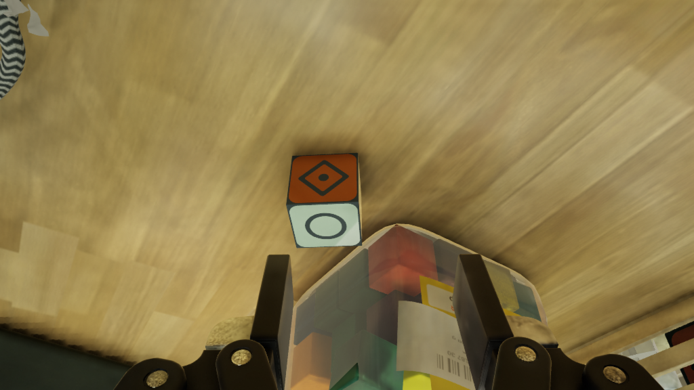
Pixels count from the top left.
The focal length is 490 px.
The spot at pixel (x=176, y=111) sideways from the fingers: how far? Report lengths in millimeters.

78 mm left

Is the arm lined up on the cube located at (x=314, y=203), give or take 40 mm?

yes

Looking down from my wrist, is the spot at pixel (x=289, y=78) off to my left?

yes

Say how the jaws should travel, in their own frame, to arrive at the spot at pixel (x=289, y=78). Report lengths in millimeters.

31 mm left, 49 mm up, 54 mm forward

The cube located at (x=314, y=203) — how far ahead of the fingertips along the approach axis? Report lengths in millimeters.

37 mm

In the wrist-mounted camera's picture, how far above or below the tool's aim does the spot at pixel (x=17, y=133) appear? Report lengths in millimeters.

23 mm up

